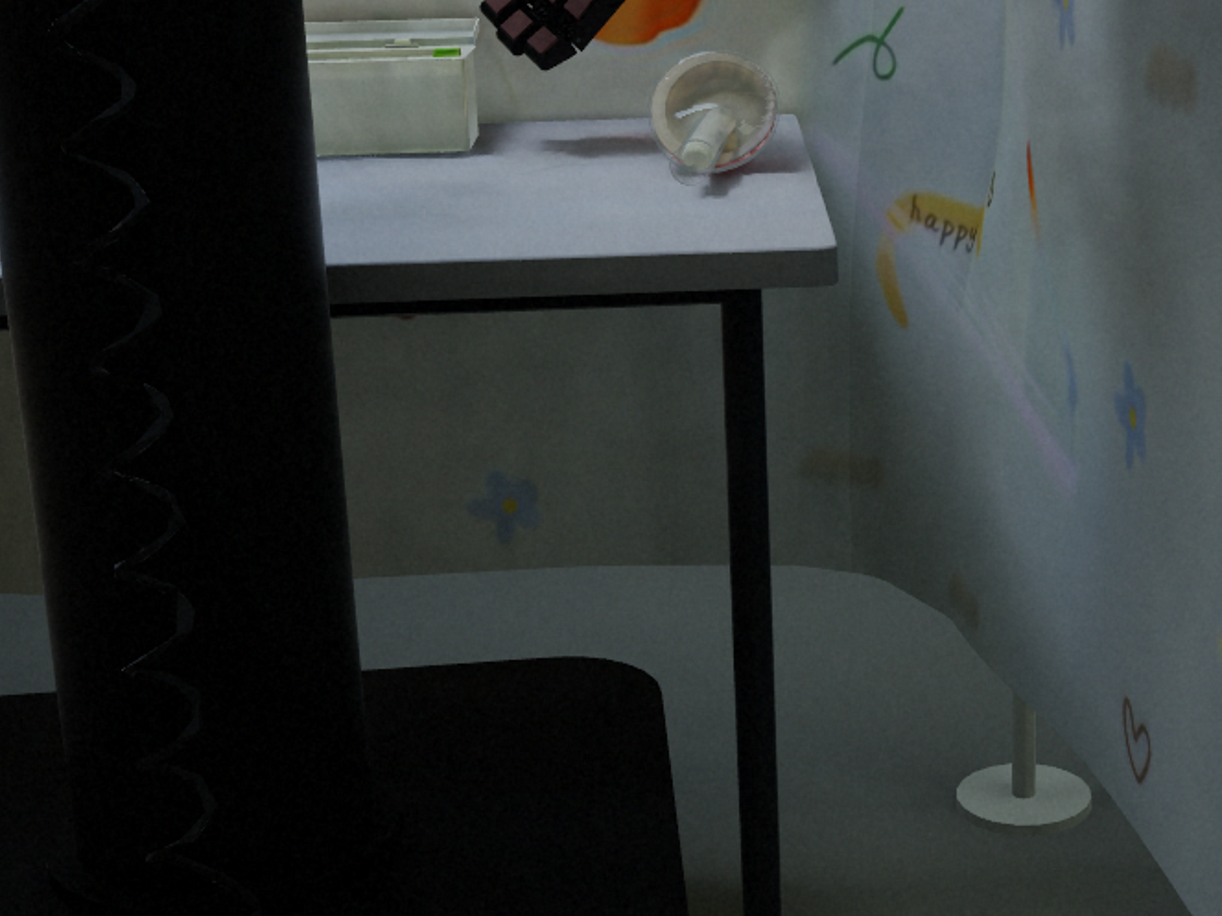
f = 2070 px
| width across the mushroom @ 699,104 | 10 cm |
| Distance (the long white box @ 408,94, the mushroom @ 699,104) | 25 cm |
